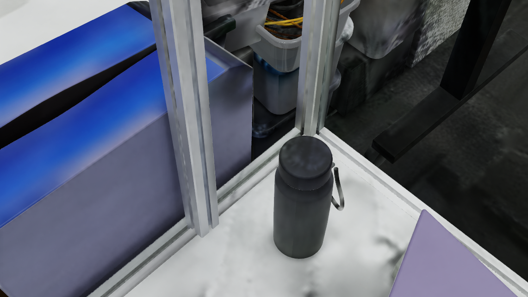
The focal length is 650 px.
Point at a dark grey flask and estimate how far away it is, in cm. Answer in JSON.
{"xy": [309, 210], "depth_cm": 86.5}
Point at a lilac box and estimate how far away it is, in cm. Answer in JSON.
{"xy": [433, 283], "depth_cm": 89.7}
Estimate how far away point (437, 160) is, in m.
2.04
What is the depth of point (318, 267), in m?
0.99
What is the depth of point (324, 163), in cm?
81.8
